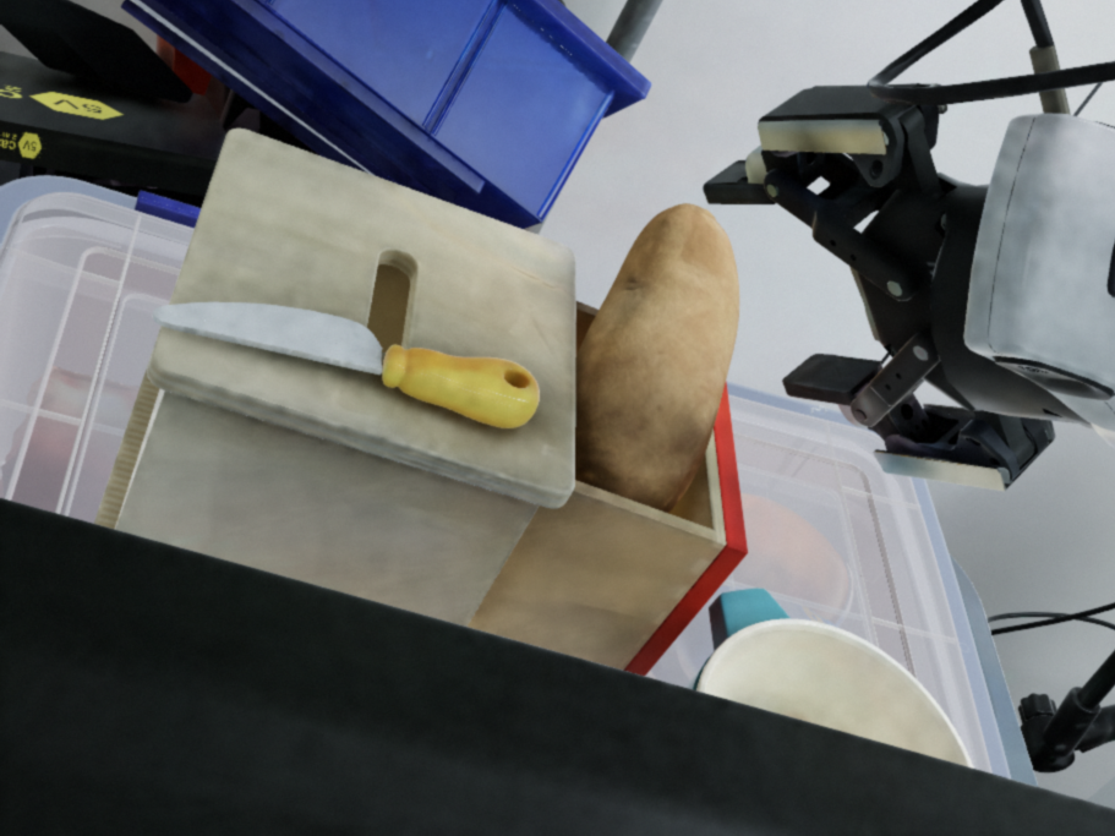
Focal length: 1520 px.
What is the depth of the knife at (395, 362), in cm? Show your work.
Real size ≈ 12.2 cm
Edge pixels: (187, 303), (538, 403)
Size in the image = √((538 - 187)² + (403 - 303)²) = 365 px
Distance from the camera = focal length × real size / size in the image = 1520 × 12.2 / 365 = 50.8 cm
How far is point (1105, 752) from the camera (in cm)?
212.5
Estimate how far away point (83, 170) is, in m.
0.802
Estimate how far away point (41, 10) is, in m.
0.905
